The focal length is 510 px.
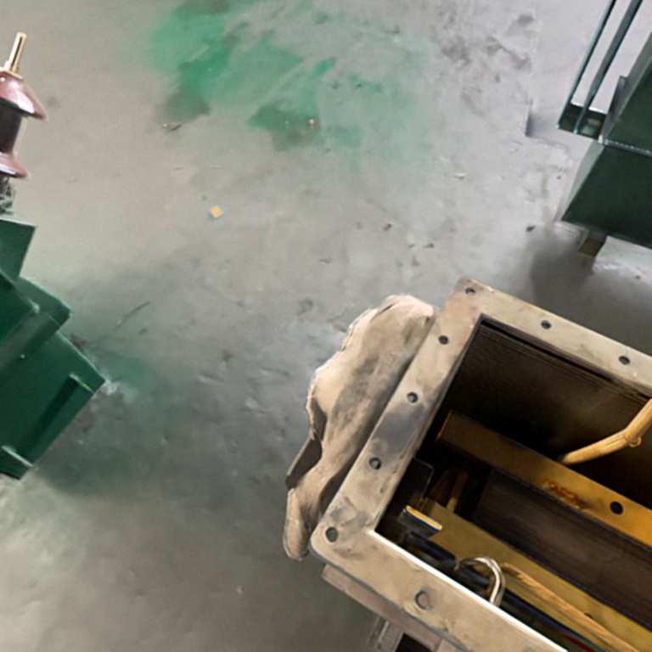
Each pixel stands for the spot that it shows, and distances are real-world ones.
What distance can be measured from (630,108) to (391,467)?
122.1 cm

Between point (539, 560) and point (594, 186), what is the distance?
123.7 centimetres

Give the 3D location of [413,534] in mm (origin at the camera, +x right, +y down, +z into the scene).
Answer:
(104, 246, 600)

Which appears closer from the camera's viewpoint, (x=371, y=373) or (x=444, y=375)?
(x=444, y=375)

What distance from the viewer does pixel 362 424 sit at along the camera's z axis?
0.607 metres

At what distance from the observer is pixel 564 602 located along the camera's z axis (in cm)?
53.9

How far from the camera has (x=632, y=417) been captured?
59.6cm

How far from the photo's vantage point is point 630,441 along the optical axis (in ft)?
1.683

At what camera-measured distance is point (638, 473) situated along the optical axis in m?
0.690

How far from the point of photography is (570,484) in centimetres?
62.6

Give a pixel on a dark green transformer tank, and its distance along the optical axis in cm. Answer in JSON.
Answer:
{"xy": [621, 202], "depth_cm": 147.4}

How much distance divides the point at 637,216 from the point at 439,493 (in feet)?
3.896

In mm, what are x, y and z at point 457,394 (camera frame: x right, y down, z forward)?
(205, 107, 794)

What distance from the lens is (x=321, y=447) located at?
2.374ft

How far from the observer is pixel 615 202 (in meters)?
1.484

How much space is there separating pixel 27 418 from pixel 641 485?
48.88 inches

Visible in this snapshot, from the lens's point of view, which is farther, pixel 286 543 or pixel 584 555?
pixel 286 543
